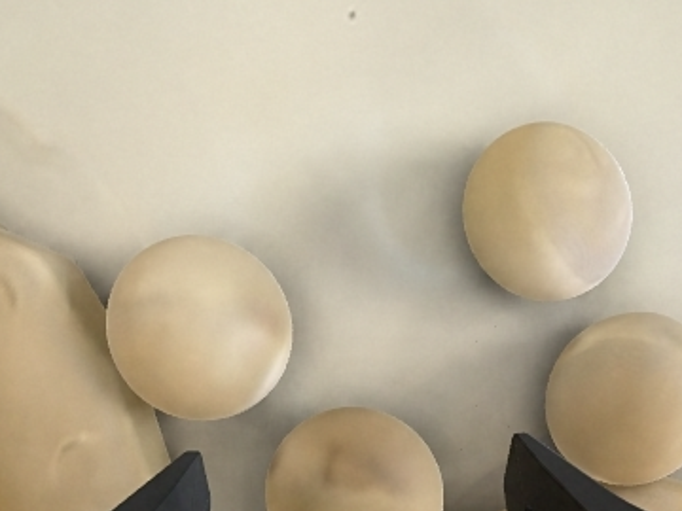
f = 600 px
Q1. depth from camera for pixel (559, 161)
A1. The camera is 0.148 metres from pixel (559, 161).

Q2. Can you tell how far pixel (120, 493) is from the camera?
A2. Looks like 0.152 metres.

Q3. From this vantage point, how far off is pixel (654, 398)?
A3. 0.138 metres from the camera.

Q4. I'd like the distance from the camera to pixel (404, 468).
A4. Approximately 0.144 metres.

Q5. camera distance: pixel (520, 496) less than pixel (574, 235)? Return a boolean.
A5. true

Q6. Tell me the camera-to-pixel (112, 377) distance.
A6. I'd say 0.155 metres.

